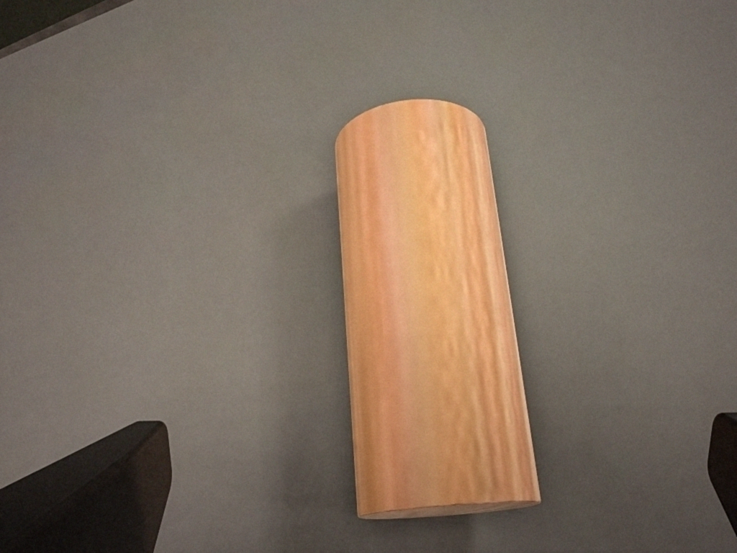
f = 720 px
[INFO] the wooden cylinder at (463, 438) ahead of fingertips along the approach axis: 0.045 metres
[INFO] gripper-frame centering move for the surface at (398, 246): left: 0.004 metres, up: 0.013 metres
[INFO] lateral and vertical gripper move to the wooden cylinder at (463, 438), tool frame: right: 0.010 metres, down: 0.023 metres
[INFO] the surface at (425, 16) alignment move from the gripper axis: right: 0.009 metres, up: 0.071 metres
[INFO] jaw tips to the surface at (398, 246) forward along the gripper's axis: 0.074 metres
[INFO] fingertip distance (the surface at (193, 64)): 0.172 metres
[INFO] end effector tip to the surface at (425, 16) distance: 0.190 metres
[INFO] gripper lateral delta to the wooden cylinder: right: 0.010 metres
